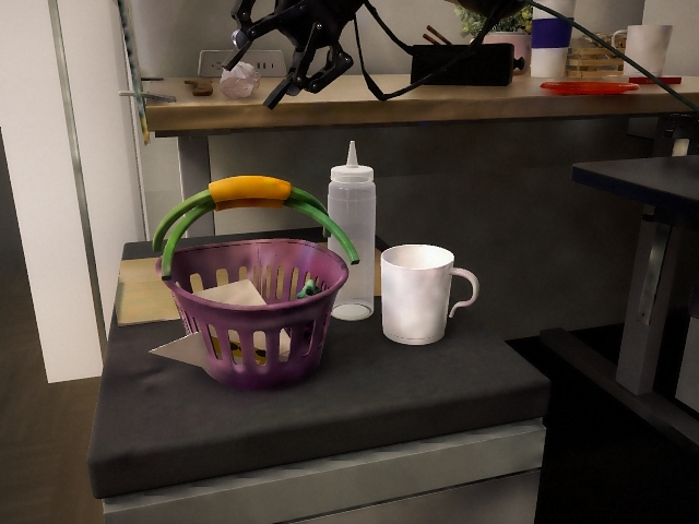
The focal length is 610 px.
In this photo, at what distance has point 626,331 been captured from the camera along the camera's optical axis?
1536mm

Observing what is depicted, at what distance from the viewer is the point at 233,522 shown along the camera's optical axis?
0.481 meters

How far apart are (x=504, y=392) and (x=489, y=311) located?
135.0cm

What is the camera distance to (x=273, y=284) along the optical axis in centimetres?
66.3

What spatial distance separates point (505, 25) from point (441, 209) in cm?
51.5

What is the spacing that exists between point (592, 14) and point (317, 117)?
124.0 cm

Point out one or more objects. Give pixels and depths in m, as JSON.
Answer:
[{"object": "purple basket", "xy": [205, 263], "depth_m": 0.648}, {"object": "white mug", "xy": [405, 293], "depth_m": 0.586}, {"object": "crumpled paper", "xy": [237, 84], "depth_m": 0.762}]

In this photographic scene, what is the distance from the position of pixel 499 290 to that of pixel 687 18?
0.851 m

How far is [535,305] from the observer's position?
1891 millimetres

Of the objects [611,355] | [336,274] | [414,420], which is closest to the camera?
[414,420]

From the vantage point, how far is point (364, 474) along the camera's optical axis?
503 millimetres

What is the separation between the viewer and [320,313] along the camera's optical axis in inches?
20.25

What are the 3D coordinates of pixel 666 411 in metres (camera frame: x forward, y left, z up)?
(1.464, -0.766, -0.360)

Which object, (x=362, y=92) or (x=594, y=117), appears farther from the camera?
(x=594, y=117)

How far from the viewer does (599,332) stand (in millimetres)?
1954

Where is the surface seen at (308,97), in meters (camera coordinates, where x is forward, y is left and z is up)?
(0.793, 0.054, 0.215)

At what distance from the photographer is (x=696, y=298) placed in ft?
2.234

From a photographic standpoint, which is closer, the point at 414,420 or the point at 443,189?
the point at 414,420
